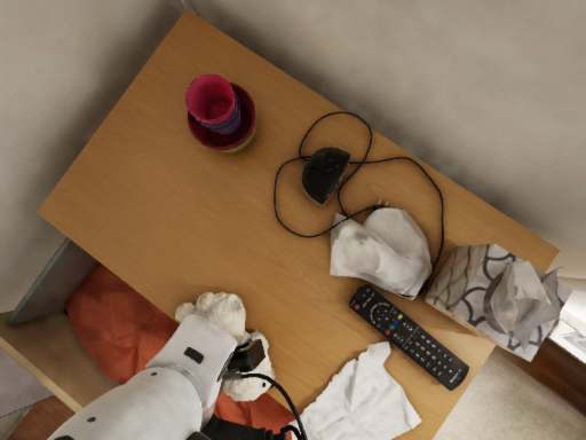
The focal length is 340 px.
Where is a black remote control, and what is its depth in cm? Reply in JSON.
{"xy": [373, 303], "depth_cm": 56.3}
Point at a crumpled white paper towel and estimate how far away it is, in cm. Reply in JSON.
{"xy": [398, 264], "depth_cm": 54.3}
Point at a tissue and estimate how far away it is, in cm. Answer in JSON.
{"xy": [513, 284], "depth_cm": 42.0}
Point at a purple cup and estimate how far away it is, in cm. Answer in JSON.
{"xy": [228, 127], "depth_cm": 57.1}
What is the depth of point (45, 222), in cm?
81.9
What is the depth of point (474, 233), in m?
0.59
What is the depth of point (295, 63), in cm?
68.4
